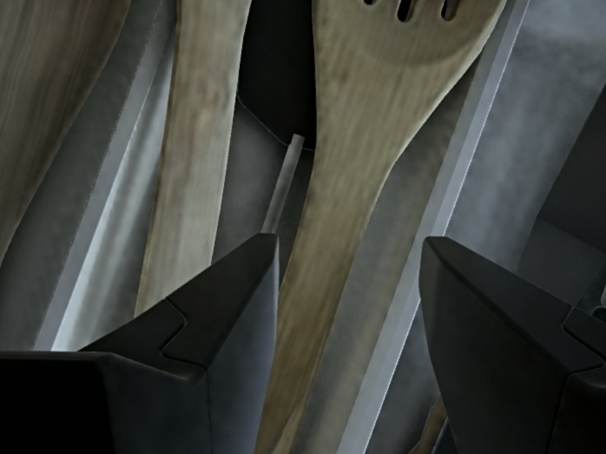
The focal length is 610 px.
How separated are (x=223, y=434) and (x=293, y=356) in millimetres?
113

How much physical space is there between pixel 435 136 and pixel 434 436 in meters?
0.102

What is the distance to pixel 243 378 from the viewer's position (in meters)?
0.078

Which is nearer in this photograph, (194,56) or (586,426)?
(586,426)

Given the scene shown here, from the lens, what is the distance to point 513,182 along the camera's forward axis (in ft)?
0.736

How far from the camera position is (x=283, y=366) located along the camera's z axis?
182 millimetres

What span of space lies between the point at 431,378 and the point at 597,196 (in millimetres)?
85

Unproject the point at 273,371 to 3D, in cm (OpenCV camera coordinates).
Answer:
(-0.9, 4.3, 18.2)

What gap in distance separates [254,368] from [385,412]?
0.481ft

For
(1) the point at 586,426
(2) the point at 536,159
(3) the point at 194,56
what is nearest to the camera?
(1) the point at 586,426

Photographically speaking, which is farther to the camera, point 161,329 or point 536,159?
point 536,159

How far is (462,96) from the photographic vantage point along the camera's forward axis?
0.576 ft

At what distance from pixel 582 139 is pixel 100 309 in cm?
16.0

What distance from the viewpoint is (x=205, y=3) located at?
15.6 cm

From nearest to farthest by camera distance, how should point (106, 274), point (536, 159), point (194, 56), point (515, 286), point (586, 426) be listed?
1. point (586, 426)
2. point (515, 286)
3. point (194, 56)
4. point (106, 274)
5. point (536, 159)

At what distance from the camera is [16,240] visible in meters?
0.196

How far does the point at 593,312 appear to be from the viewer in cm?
21.6

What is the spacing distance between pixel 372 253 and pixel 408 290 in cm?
2.4

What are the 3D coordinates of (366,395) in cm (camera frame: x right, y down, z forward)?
(1.8, 4.8, 17.2)

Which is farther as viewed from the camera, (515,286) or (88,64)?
(88,64)

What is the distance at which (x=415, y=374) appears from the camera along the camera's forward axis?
0.724 feet

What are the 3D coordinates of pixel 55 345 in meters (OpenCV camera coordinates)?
(-0.065, 0.031, 0.159)

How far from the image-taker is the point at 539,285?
20.0 centimetres
